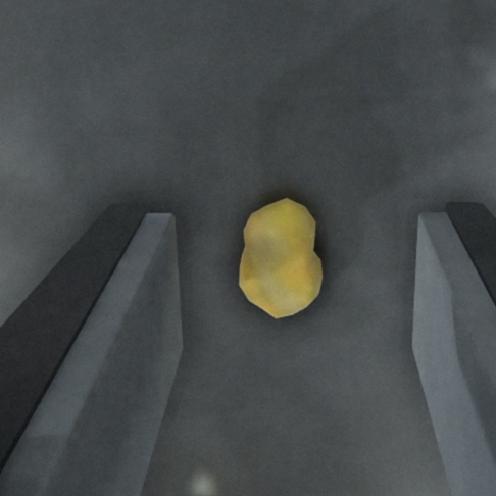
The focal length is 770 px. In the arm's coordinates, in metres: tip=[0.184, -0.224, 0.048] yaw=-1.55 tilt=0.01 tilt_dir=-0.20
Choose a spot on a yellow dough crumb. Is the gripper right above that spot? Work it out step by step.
Yellow dough crumb: at (283, 269)
Going straight down, the gripper lands at: (297, 256)
Offset right in the image ≈ -0.002 m
Offset up in the image ≈ -0.001 m
Image right, in the arm's axes = (cos(yaw), sin(yaw)) = (cos(-1.55), sin(-1.55)) = (0.021, -1.000)
Image up, in the arm's axes = (-sin(yaw), cos(yaw)) = (1.000, 0.021)
Move = offset right × image right + offset up × image up = -0.002 × (0.021, -1.000) + (-0.001) × (1.000, 0.021) = (-0.001, 0.002) m
Target = tip + move = (0.184, -0.224) + (-0.001, 0.002) = (0.183, -0.222) m
Distance to move = √((-0.001)² + 0.002²) = 0.002 m
Lined up (within 0.02 m)? 0.002 < 0.02, so yes
